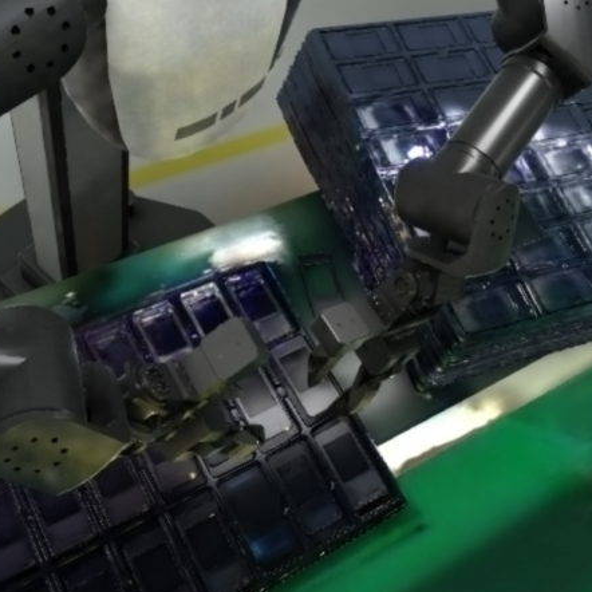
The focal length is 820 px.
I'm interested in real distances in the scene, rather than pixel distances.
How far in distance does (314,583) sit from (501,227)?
1.633ft

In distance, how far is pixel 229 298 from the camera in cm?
112.6

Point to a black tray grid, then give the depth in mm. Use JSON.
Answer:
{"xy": [272, 560], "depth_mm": 984}

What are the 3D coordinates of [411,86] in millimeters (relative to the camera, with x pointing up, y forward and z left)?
(315, 1207, -174)

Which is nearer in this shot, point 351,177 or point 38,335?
point 38,335

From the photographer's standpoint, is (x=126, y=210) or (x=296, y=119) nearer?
(x=296, y=119)

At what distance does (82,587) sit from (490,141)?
0.662 metres

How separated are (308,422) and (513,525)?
30.9 centimetres

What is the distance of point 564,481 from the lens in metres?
1.130

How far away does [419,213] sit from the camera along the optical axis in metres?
0.849

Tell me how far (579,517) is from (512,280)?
339 mm

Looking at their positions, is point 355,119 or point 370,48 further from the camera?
point 370,48

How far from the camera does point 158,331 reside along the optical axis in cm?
109.3

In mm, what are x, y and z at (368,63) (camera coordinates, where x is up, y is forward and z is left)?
(352, 1217, -110)

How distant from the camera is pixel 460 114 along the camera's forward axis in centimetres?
120.3

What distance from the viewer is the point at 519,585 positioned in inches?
41.46

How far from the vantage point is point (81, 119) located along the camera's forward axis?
1153 millimetres

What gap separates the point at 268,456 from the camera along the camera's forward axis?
1035mm
